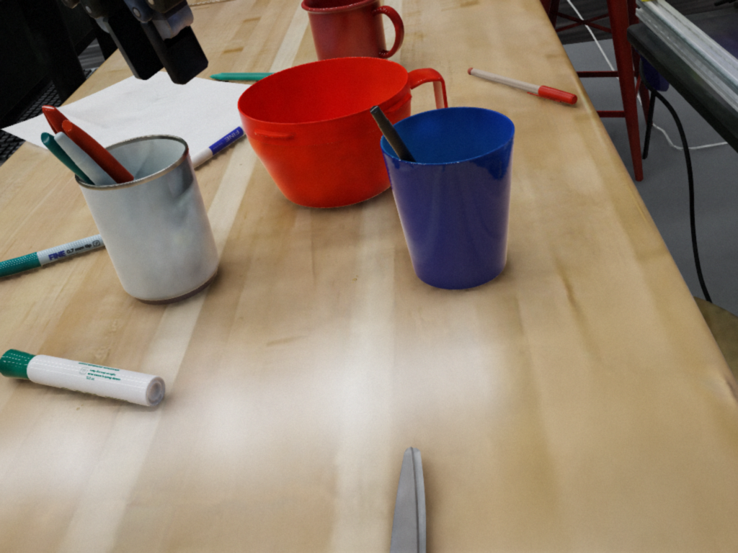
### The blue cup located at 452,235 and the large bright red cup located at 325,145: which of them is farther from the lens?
It would be the large bright red cup.

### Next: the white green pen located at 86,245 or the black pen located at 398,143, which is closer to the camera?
The black pen is nearer the lens.

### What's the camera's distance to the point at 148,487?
Depth: 39 cm.

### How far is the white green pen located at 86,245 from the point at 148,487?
27 cm

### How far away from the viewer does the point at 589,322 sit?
Somewhere near 45 cm.

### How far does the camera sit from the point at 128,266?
Its depth is about 51 cm.

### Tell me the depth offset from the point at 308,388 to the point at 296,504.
-7 cm, approximately.

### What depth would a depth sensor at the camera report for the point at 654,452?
Roughly 36 cm from the viewpoint.

